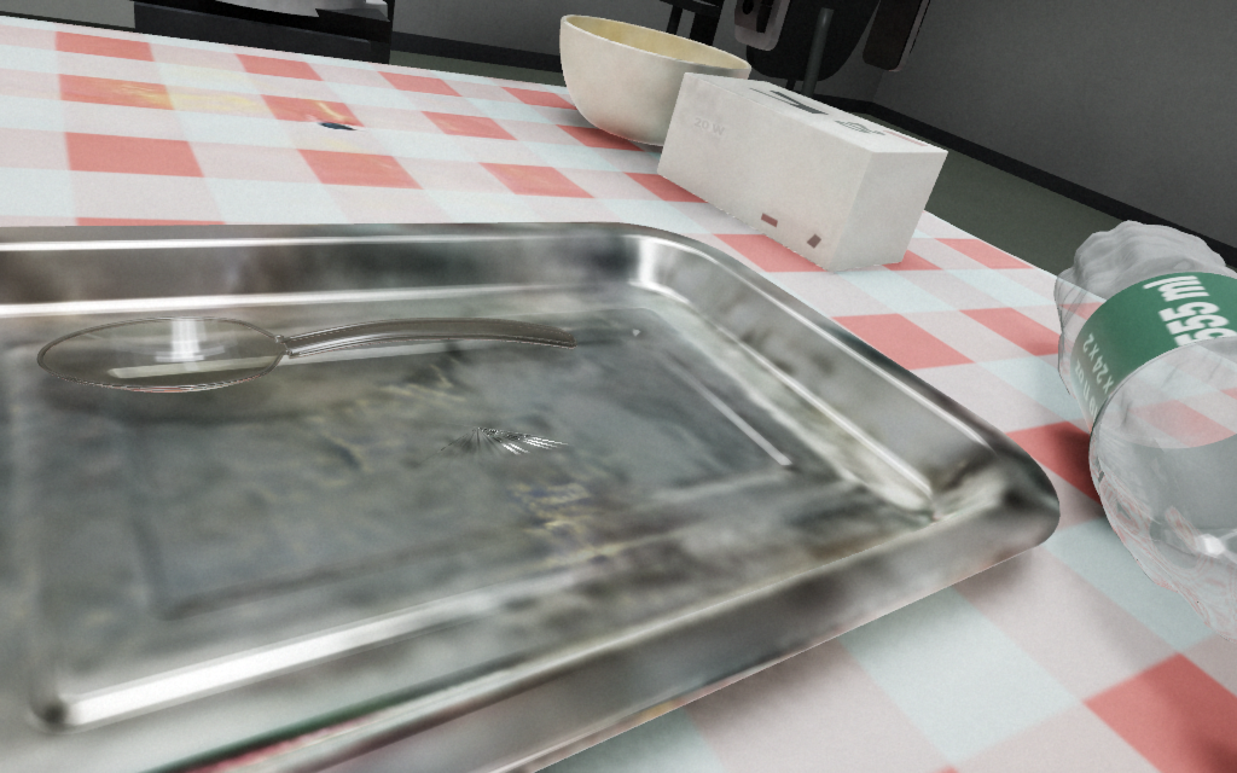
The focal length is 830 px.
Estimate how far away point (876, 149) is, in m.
0.344
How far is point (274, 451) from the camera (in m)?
0.172
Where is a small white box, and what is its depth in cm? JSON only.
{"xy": [807, 167], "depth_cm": 36.6}
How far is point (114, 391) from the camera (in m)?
0.176
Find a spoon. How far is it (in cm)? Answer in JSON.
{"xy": [137, 346], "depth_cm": 18.5}
